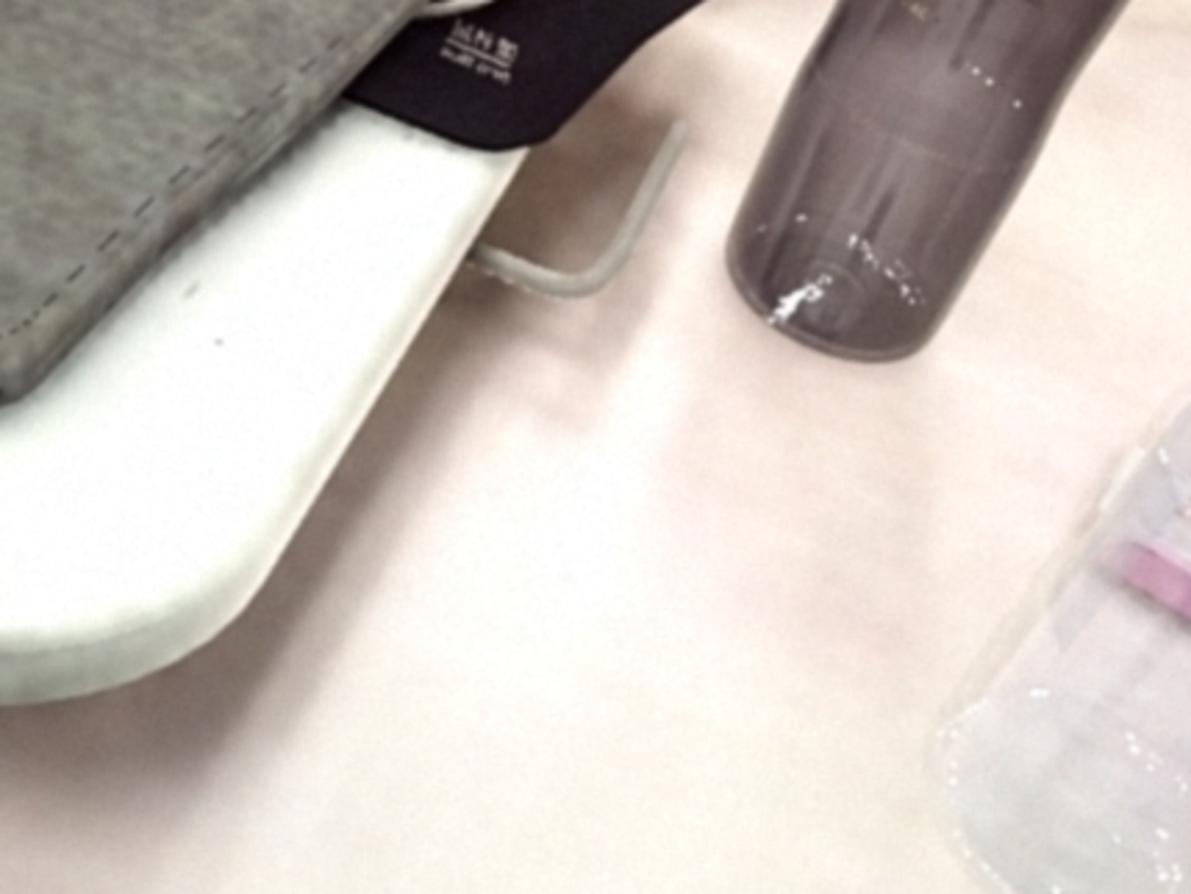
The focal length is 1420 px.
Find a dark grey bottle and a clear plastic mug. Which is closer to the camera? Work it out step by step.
Dark grey bottle: pixel (875, 167), depth ≈ 36.5 cm
Clear plastic mug: pixel (1106, 773), depth ≈ 25.7 cm
Comparison: 25.7 < 36.5
Answer: clear plastic mug
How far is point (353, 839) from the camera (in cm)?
25.9
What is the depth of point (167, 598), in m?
0.209
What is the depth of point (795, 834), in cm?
29.1
